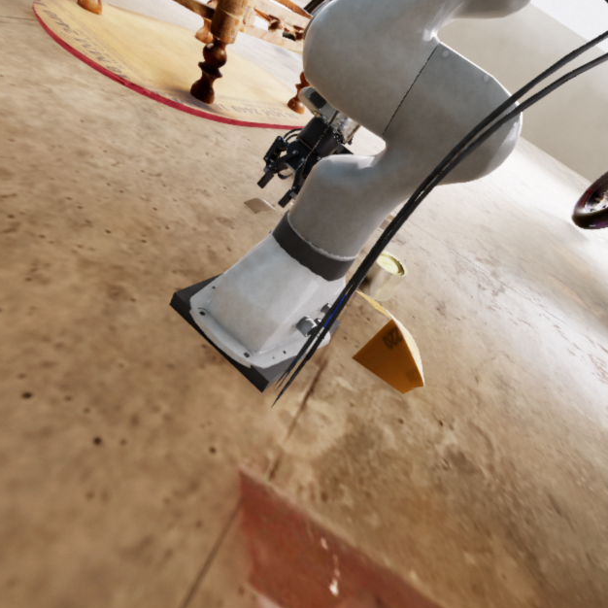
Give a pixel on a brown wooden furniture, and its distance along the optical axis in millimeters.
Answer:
(147, 69), 1109 millimeters

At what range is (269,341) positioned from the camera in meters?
0.54

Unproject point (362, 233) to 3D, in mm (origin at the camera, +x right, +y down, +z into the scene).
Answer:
(72, -86, 530)

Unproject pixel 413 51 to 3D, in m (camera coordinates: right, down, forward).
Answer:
(0.106, -0.244, 0.418)

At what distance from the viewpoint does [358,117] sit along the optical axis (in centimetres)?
47.1

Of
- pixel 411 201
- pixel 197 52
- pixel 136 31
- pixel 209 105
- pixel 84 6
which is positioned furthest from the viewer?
pixel 197 52

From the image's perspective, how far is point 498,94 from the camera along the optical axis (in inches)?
16.88

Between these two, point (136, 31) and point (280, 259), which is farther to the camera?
point (136, 31)

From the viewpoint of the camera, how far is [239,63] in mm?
1616

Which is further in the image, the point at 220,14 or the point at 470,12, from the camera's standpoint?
the point at 220,14

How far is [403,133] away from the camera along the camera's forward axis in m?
0.45

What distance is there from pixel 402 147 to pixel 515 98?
133 millimetres

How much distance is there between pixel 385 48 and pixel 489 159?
153 mm

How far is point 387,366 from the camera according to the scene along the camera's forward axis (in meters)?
0.67

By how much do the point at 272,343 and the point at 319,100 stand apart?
1.647 feet

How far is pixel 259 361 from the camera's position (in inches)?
21.14

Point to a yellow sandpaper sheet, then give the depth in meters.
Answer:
(393,354), 0.667 meters

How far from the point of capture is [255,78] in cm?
157.5

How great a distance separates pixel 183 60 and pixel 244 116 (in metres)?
0.31
